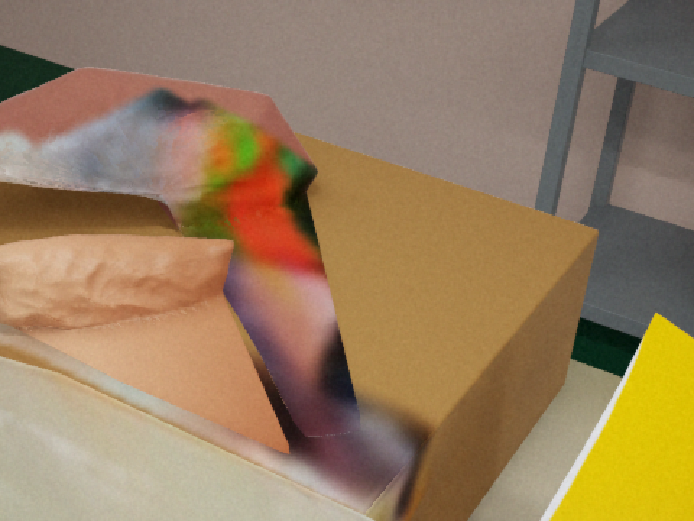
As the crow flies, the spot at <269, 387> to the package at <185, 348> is 75 millimeters.
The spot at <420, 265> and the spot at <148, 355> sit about 273 millimeters from each other.
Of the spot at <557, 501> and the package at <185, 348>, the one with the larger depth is the package at <185, 348>.
